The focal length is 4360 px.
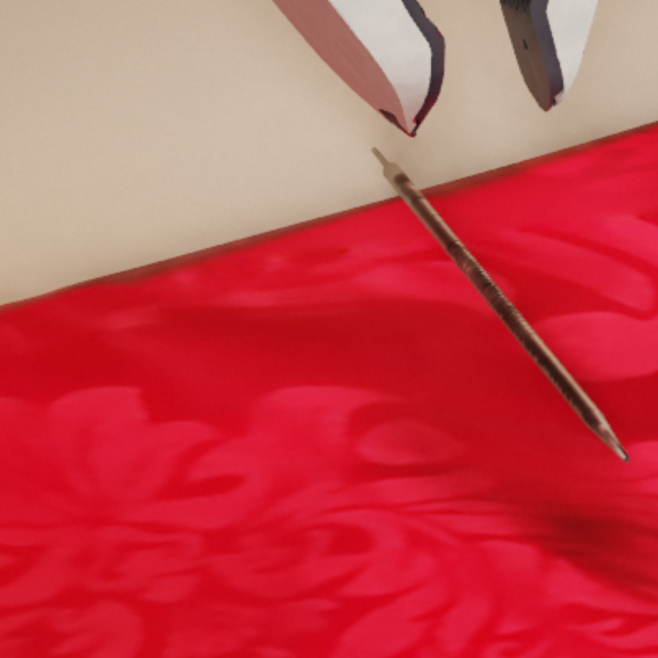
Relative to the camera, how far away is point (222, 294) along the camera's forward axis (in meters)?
0.756

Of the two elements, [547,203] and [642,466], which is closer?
[642,466]

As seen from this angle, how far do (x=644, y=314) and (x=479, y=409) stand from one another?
48 mm

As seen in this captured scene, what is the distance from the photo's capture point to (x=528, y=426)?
69.5cm

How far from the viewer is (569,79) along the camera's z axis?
715 mm

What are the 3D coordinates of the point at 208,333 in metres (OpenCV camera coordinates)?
(-0.021, 0.001, 0.741)

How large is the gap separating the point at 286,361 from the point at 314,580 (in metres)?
0.076

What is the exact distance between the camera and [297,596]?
65.4cm

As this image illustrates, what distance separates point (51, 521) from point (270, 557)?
43 millimetres

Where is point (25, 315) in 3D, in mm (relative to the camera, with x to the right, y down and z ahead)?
(-53, -2, 757)

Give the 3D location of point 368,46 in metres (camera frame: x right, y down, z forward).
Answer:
(0.006, -0.045, 0.688)

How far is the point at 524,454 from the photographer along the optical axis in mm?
685

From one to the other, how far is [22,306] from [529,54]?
0.341 feet

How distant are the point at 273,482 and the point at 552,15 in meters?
0.091

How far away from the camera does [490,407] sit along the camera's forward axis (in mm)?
702

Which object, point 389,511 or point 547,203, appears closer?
point 389,511

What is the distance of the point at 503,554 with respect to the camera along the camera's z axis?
653 millimetres

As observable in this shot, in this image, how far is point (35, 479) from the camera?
70.4 cm

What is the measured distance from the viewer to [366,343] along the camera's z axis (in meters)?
0.730

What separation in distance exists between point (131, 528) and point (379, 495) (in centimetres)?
4.1
